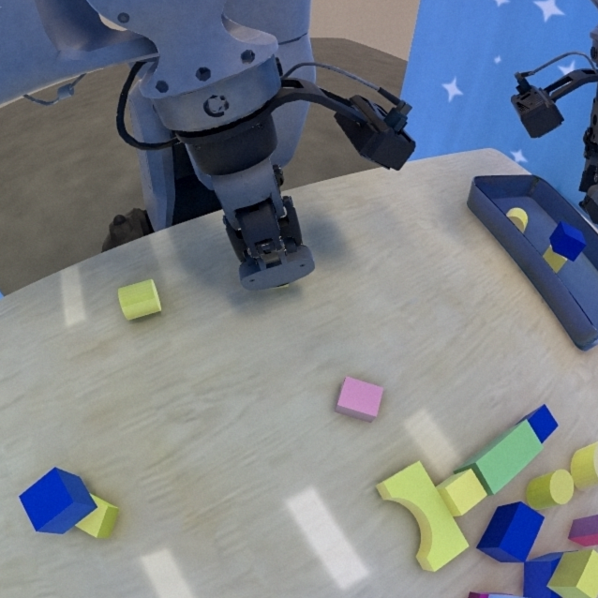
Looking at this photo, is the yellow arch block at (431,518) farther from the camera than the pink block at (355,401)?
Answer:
No
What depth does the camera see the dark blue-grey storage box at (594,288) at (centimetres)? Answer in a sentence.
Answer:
The dark blue-grey storage box at (594,288) is at a depth of 35.0 centimetres.
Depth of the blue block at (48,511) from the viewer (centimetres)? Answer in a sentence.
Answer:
The camera sees the blue block at (48,511) at a depth of 13.3 centimetres.
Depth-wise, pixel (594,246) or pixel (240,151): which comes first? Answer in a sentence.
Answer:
Between pixel (240,151) and pixel (594,246), the nearer to the camera turns out to be pixel (240,151).
